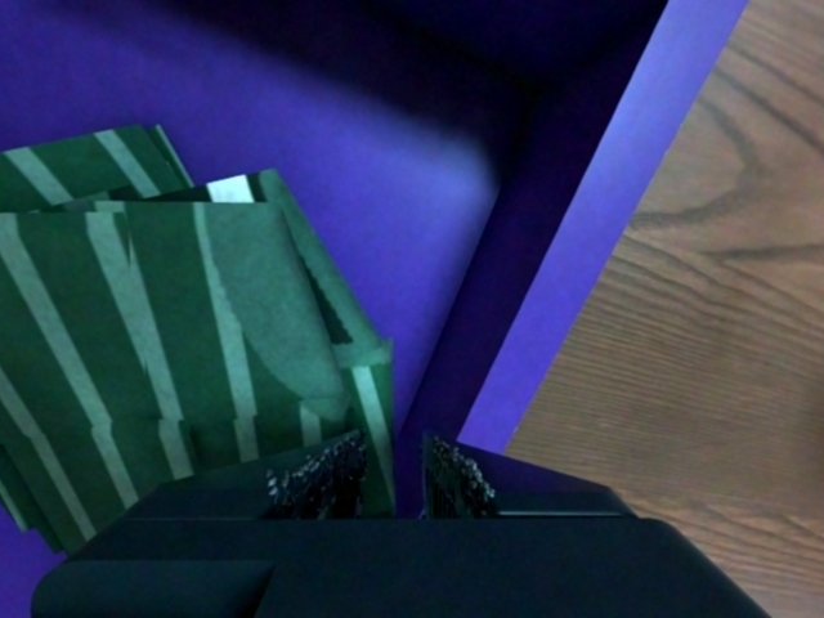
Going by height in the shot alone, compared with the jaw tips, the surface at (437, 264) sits higher.
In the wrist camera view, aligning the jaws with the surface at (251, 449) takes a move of 0.059 m to the left and 0.008 m down.
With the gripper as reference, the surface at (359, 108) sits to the left.
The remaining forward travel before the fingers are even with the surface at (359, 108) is 0.045 m.
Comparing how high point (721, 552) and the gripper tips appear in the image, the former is lower.
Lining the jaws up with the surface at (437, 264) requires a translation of 0.023 m to the right and 0.070 m up.
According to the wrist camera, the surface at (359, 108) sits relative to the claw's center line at 0.142 m up.
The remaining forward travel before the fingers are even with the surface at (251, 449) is 0.012 m.
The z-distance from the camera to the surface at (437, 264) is 0.170 m.
